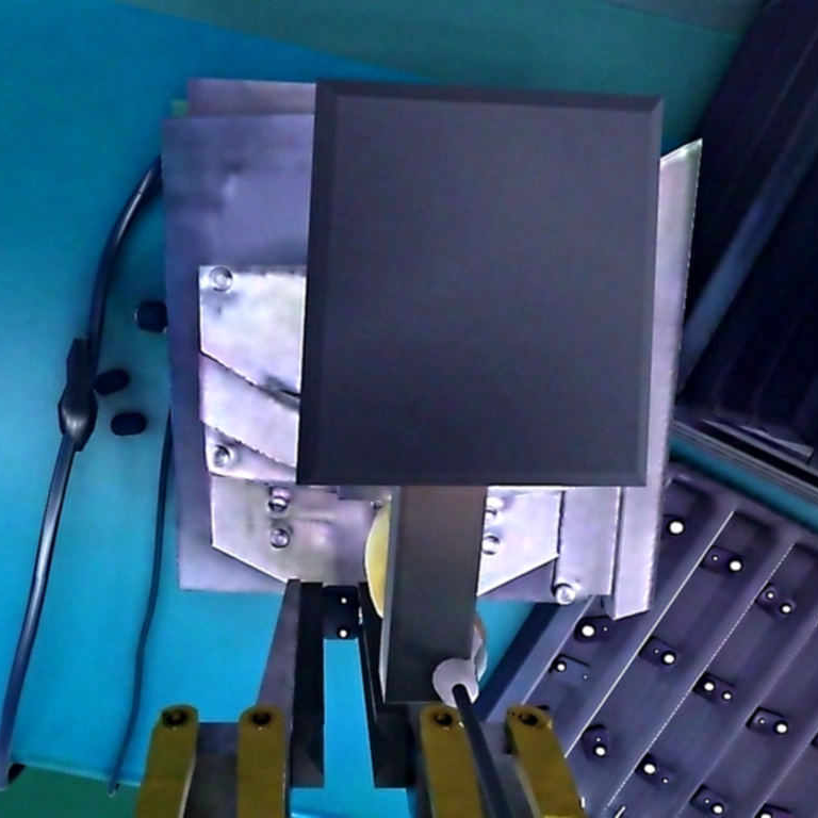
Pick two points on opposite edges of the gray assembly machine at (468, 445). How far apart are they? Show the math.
Actual size ≈ 17.8 cm
Opposite edges: (171, 414), (667, 466)
Size in the image = √((667 - 171)² + (466 - 414)²) = 499 px
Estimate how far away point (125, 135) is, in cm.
27.6
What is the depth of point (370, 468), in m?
0.060
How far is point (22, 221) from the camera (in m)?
0.283
